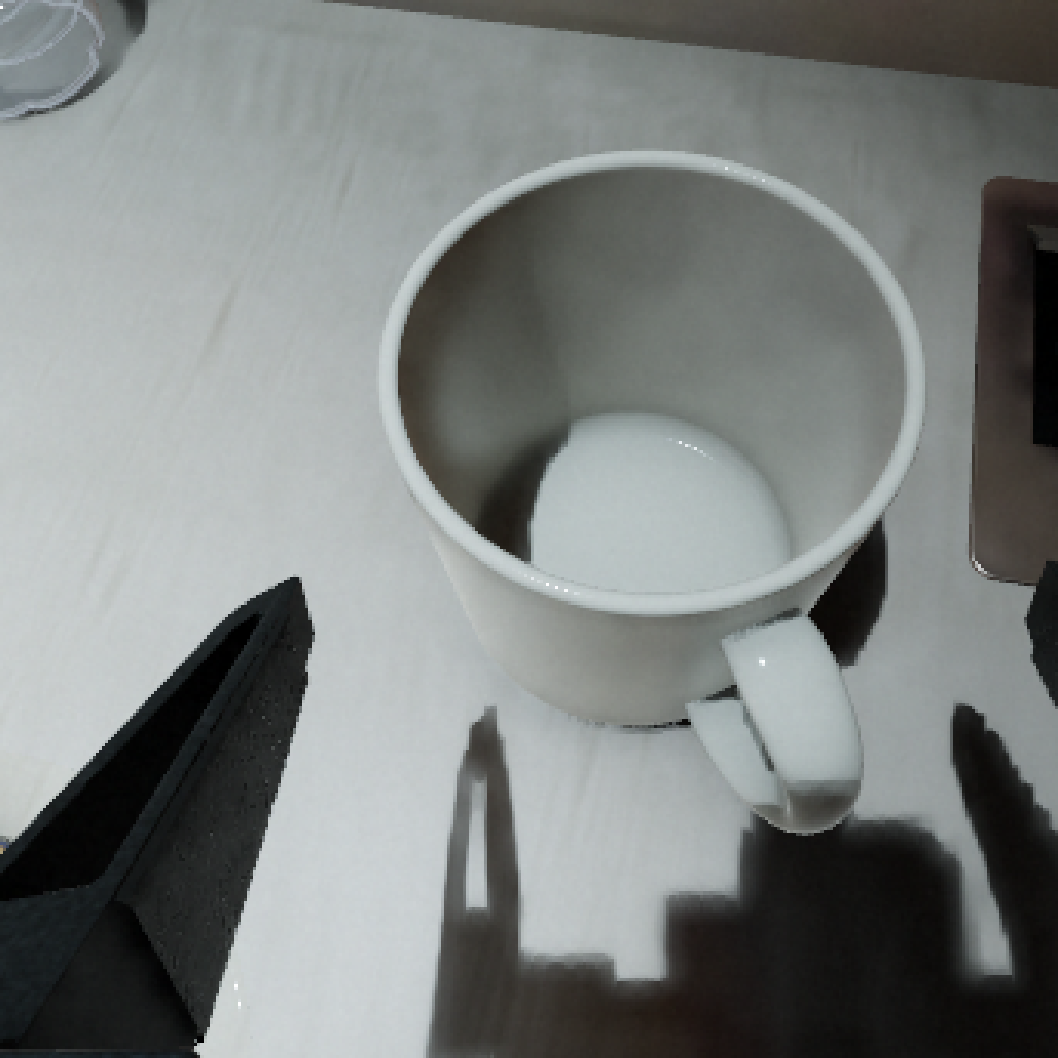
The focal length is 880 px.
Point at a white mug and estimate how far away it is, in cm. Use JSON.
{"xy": [680, 547], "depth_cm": 22.6}
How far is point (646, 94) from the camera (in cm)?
29.4
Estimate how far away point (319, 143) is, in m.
0.288
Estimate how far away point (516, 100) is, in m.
0.294
